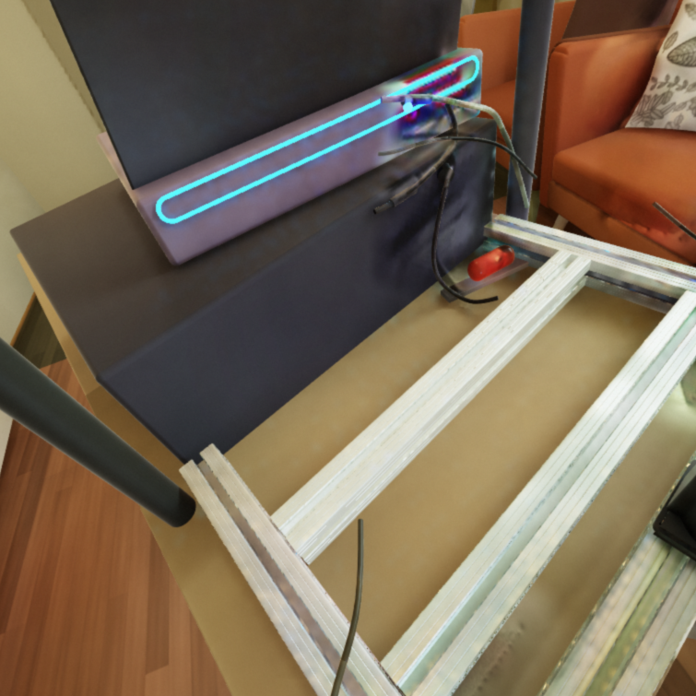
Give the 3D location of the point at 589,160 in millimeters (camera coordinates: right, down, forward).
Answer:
(732, -568, 1231)

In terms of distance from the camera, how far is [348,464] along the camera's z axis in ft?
1.144

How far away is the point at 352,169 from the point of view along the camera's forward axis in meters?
0.429

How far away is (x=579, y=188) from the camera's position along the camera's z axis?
49.52 inches

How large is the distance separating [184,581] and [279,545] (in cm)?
10.5

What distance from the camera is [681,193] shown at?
3.370 feet

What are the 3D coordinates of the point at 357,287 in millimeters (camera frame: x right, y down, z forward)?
(10, -67, 446)

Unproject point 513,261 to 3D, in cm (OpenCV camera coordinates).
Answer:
(20.7, -10.9, 50.9)

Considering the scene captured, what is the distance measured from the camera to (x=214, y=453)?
384 millimetres

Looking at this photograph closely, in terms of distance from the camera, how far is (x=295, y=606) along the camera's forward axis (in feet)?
0.962

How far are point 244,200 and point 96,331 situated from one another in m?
0.176

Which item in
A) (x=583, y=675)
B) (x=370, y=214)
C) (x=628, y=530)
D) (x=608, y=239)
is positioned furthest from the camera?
(x=608, y=239)

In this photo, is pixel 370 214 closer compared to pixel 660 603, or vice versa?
pixel 660 603

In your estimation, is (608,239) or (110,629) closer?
(110,629)

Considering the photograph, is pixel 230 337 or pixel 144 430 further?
pixel 144 430

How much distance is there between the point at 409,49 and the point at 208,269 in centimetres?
31.3

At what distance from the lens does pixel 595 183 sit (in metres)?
1.187

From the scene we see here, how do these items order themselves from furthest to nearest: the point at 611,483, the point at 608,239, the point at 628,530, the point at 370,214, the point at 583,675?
the point at 608,239 > the point at 370,214 > the point at 611,483 > the point at 628,530 > the point at 583,675

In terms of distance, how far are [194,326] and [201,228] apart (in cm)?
10.4

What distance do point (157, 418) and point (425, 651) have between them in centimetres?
26.9

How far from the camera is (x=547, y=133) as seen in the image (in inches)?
52.04

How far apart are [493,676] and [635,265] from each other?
409 mm

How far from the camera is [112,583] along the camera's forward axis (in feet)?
3.661
